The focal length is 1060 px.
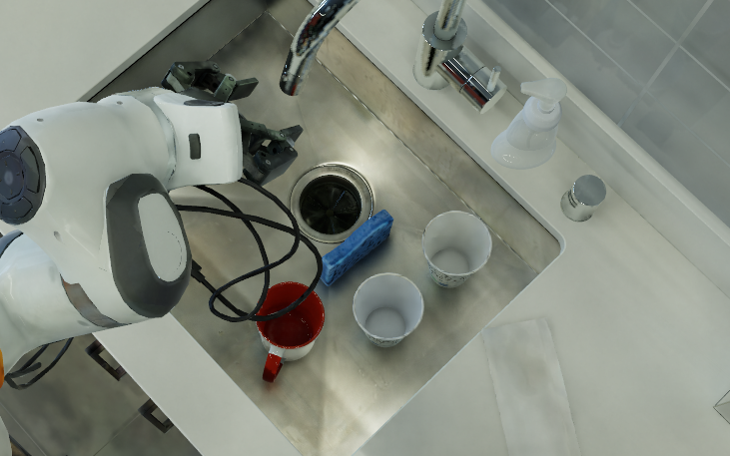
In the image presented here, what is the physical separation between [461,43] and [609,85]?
0.179 metres

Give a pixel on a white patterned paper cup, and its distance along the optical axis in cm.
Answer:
[390,304], 142.5 cm

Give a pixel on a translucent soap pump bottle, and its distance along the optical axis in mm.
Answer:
(530, 153), 1288 mm

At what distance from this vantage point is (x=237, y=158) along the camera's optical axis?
852mm

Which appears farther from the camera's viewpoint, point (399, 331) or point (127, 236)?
point (399, 331)

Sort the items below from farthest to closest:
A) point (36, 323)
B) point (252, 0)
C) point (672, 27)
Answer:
point (252, 0) > point (672, 27) > point (36, 323)

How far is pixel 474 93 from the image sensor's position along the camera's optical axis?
127.3 centimetres

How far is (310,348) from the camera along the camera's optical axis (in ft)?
4.580

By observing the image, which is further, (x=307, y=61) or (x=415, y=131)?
(x=415, y=131)

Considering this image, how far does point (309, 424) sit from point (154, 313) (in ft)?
2.043

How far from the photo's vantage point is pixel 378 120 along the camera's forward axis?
1518mm

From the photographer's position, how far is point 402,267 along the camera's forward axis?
146.4 cm

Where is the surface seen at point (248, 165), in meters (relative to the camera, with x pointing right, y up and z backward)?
(-0.106, 0.057, -0.957)

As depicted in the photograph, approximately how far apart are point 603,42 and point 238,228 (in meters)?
0.574

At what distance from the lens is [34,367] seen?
926 mm

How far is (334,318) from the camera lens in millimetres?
1438

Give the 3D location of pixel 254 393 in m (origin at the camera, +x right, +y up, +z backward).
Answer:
(-0.147, -0.221, -1.394)

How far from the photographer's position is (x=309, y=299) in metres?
1.364

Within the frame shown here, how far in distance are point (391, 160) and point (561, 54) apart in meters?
0.350

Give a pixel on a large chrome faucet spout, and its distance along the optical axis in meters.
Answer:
(322, 24), 0.998 meters

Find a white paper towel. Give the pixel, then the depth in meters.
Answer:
(530, 395), 1.247 meters
